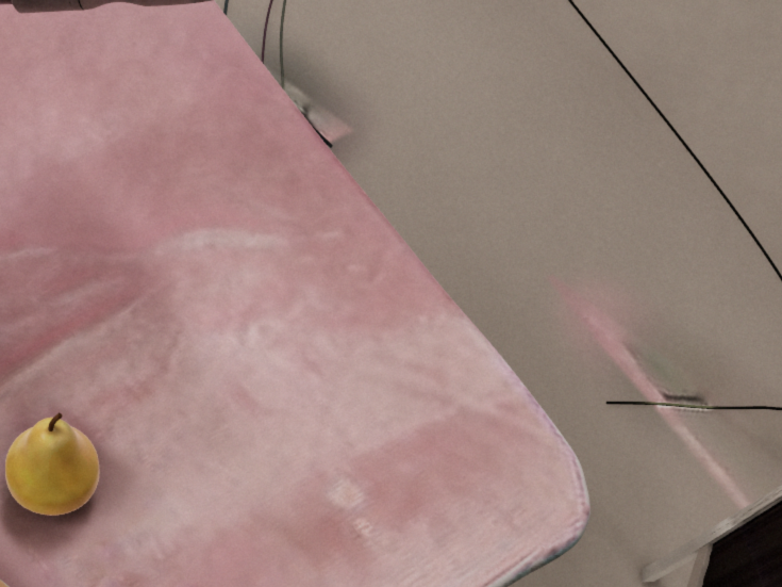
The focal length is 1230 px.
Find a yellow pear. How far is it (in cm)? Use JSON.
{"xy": [36, 458], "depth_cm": 91.3}
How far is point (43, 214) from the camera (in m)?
1.083
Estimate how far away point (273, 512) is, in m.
0.999
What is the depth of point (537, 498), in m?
1.041
